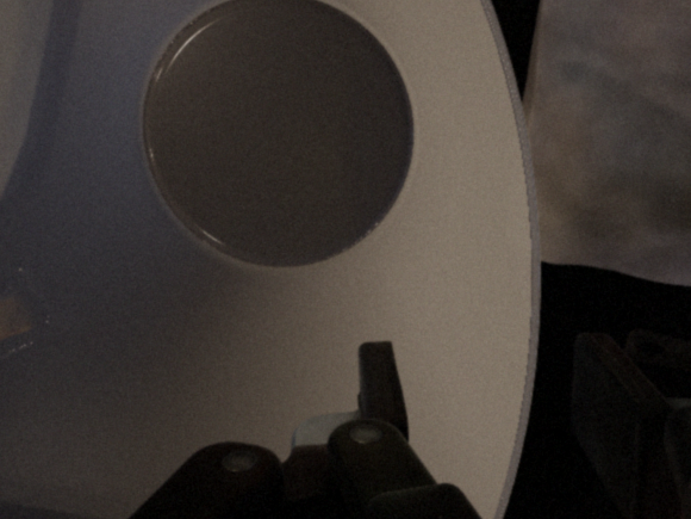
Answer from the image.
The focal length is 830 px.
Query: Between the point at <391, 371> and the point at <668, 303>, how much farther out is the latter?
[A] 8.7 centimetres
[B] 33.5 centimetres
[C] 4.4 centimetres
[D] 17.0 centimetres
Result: [B]
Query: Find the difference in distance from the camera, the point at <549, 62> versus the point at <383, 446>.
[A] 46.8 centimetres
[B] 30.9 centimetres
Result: [B]
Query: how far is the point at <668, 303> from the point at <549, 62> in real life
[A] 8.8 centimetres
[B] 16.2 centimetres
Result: [B]
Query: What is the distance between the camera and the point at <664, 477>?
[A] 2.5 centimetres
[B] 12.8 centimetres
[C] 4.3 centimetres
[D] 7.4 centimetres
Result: [B]
